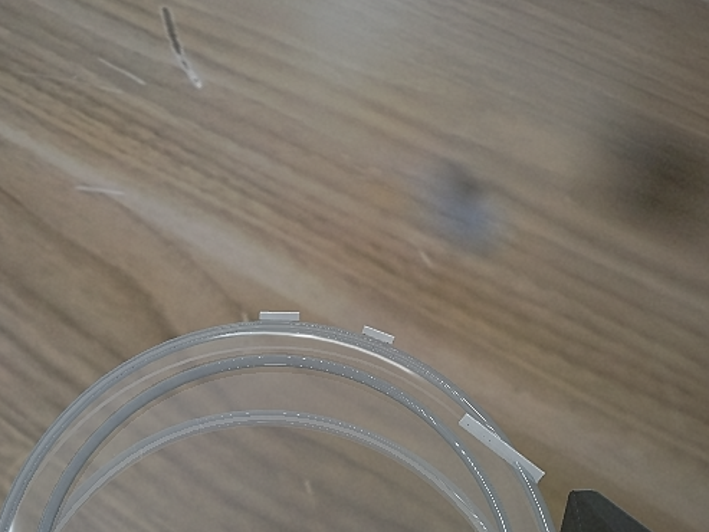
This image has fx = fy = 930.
Input: Please find the distance between the point at x=160, y=130 and the gripper's fingertips. No need to be exact.
Output: 19cm
